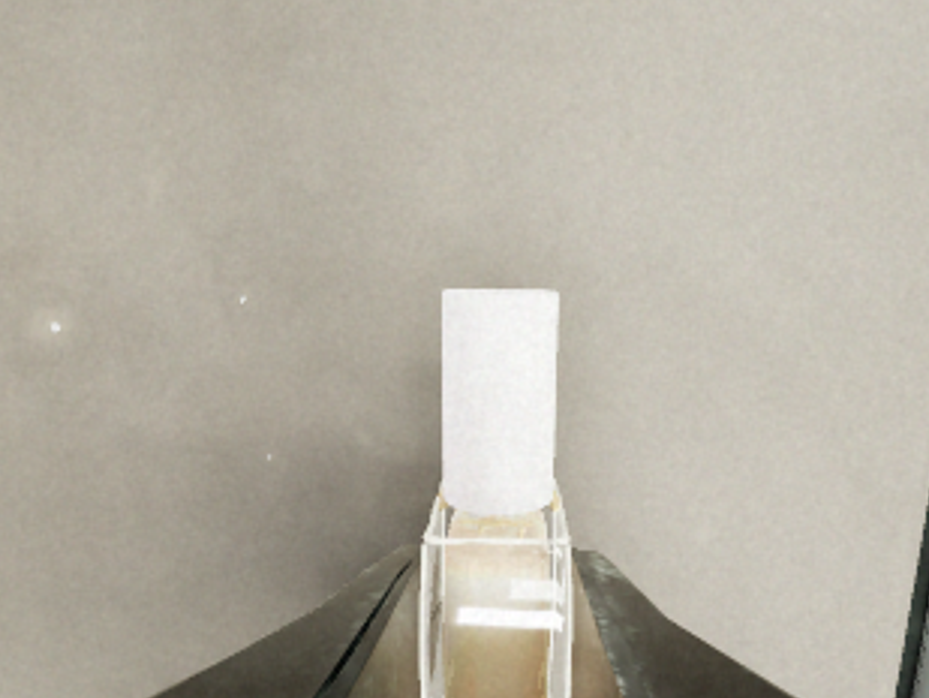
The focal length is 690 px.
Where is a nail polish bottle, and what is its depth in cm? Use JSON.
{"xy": [515, 672], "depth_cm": 8.6}
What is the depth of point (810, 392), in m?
0.13
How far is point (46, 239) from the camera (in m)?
0.12
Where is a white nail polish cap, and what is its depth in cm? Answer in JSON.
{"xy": [518, 377], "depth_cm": 8.4}
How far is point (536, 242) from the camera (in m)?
0.12
